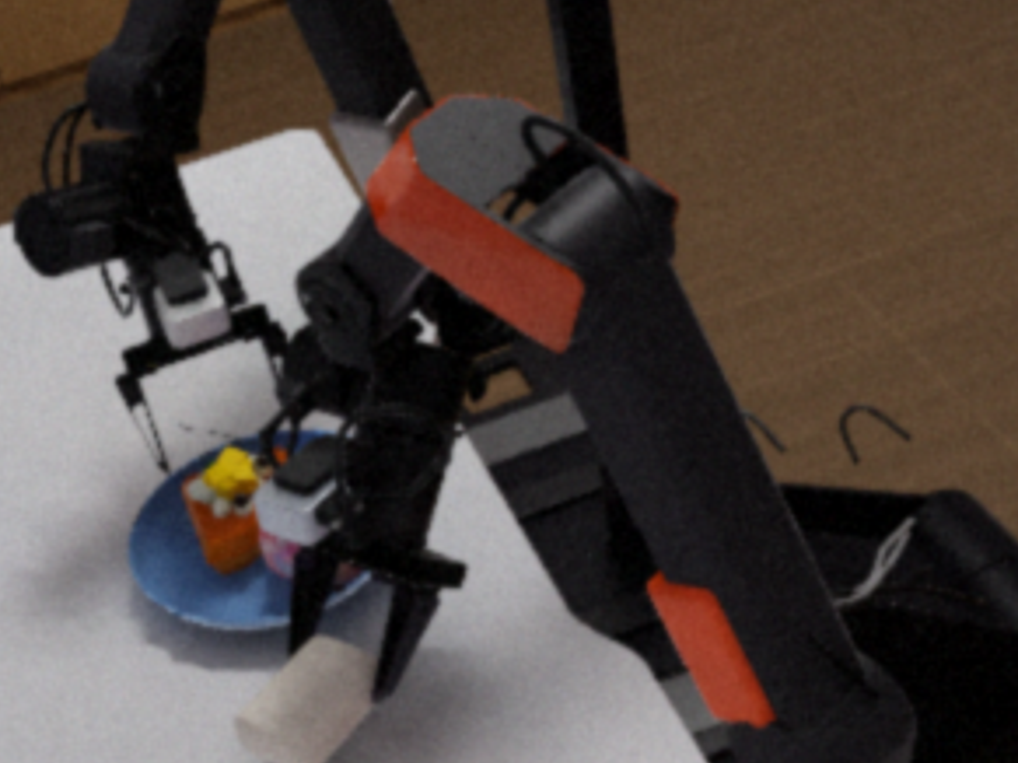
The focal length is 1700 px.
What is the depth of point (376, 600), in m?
1.132
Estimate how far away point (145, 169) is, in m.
1.157
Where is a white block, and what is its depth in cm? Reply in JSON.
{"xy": [288, 705], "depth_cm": 99.6}
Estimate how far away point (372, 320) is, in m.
0.933
